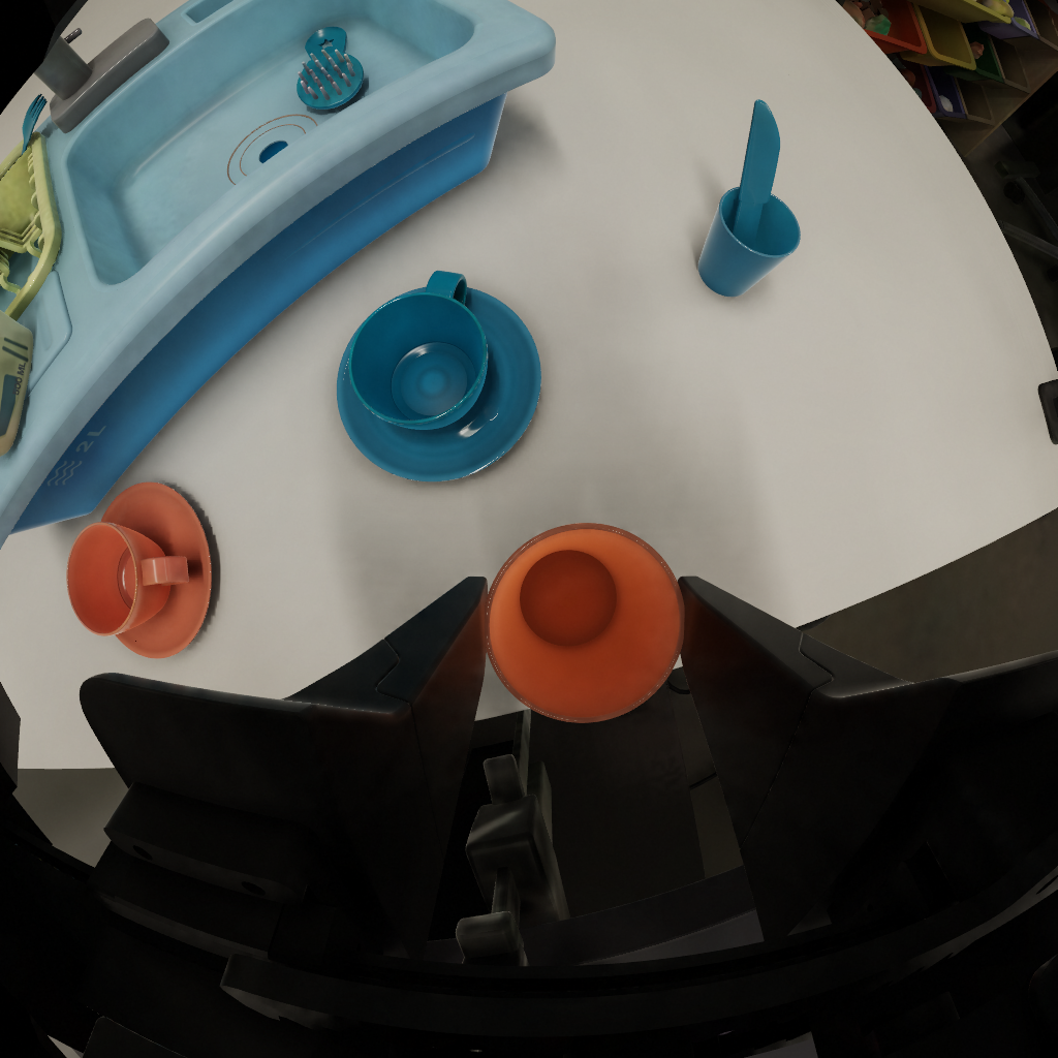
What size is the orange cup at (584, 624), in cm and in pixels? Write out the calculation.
Actual size ≈ 4.1 cm
Endpoints: (584, 522), (584, 722)
Apparent size = 722 - 522 = 200 px
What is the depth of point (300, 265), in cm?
21.3
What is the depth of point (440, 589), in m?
0.24
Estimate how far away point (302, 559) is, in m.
0.24
